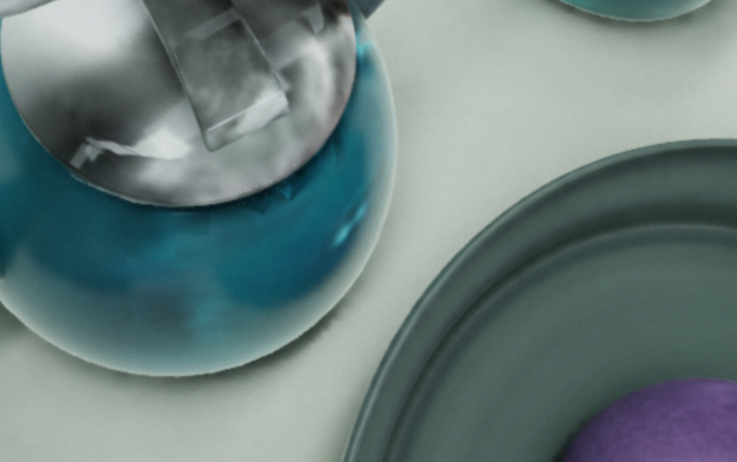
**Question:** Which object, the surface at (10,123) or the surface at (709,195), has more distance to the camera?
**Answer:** surface at (709,195)

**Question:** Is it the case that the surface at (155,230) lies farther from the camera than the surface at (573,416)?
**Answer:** no

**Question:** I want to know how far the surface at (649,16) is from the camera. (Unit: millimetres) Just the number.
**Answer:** 267

